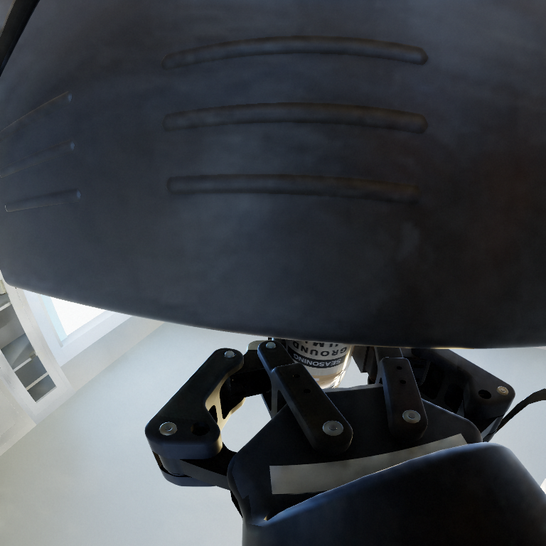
1. At what distance from the camera does the spot at (381,451) appear, in inches?
2.5 inches
2. At what distance from the camera does the spot at (226,498) appear, in inches?
42.9 inches
3. At what distance from the camera does the spot at (247,412) appear, in inches?
64.4 inches
4. At what distance from the camera does the spot at (545,199) appear, in inches?
1.3 inches
5. At what distance from the camera does the spot at (376,83) appear, in inches?
1.3 inches
6. At what distance from the camera does the spot at (160,393) appear, in inches?
68.3 inches
7. Estimate how far from the lens the spot at (100,207) is. In inches, please.
2.0 inches
